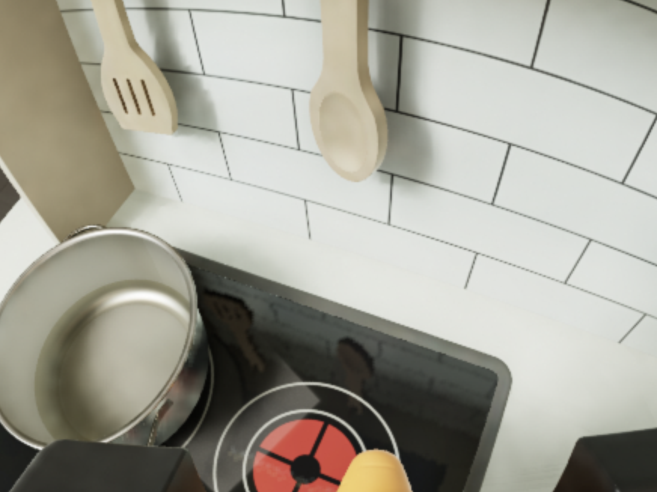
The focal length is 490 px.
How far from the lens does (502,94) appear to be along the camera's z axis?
0.172 m

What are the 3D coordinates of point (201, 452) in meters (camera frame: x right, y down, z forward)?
(-0.064, 0.100, 0.221)

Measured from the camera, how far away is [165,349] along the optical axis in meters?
0.256

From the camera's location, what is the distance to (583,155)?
173 millimetres

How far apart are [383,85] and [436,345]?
0.445 feet

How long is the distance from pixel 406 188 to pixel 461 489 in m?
0.147

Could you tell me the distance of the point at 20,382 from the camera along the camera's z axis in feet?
0.727

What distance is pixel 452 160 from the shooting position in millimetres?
207

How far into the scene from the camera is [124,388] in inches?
9.56

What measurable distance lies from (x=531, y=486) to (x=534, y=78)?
0.184 m

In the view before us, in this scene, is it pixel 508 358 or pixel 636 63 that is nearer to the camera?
pixel 636 63

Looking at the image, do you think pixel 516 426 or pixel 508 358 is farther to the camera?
pixel 508 358

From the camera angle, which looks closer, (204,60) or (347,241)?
(204,60)

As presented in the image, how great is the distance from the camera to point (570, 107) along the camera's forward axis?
16.1cm

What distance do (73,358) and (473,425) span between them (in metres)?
0.227

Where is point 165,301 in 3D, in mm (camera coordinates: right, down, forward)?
(-96, 31, 274)

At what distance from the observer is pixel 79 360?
0.837ft

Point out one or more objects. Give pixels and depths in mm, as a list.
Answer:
- wooden slotted spatula (134, 101): 230 mm
- silver pot (134, 357): 254 mm
